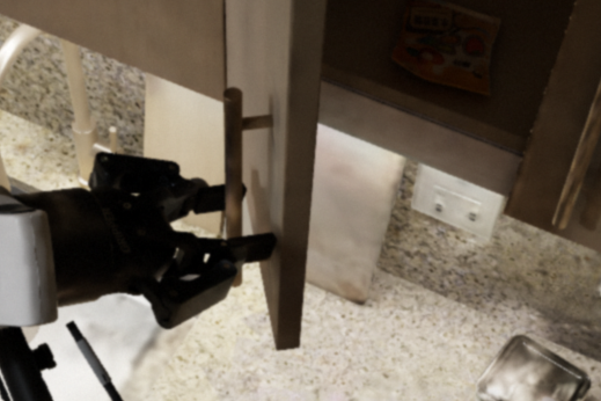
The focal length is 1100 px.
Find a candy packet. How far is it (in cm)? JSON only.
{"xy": [452, 39], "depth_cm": 94.5}
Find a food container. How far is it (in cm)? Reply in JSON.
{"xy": [526, 377], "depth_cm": 144.9}
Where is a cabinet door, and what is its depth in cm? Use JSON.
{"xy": [261, 102], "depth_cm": 75.3}
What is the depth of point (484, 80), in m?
0.934
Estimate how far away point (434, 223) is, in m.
1.494
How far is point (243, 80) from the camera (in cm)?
84.7
